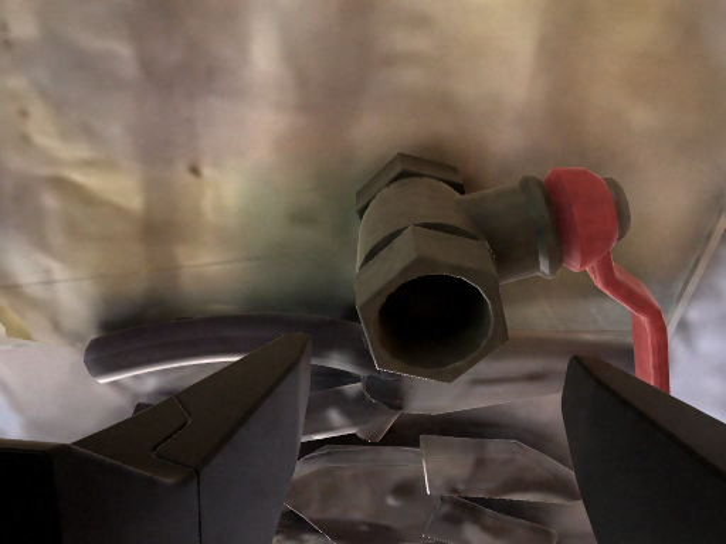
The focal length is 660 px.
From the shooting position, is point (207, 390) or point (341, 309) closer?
point (207, 390)

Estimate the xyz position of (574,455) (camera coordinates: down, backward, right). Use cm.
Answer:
(2.9, -10.3, 3.3)

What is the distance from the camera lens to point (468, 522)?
21.1 centimetres

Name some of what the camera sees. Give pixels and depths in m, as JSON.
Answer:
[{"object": "grey valve", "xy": [437, 289], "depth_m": 0.130}]

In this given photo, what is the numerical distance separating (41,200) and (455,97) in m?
0.106

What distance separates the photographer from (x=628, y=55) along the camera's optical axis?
0.477 feet

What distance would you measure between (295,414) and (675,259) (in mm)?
119

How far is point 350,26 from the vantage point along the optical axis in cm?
14.2

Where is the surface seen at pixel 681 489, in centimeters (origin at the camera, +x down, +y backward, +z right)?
(2.5, -7.4, 3.6)

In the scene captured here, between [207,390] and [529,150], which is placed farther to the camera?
[529,150]

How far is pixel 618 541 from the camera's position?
3.44 inches

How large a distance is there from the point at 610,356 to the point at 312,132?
9.6 cm

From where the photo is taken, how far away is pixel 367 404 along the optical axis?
18.3cm

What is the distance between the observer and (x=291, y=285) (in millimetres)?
178

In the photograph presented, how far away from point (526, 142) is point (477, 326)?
5.2 cm

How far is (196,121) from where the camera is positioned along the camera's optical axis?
5.99 inches

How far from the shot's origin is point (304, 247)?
17.1 cm

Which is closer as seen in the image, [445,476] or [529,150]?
[529,150]
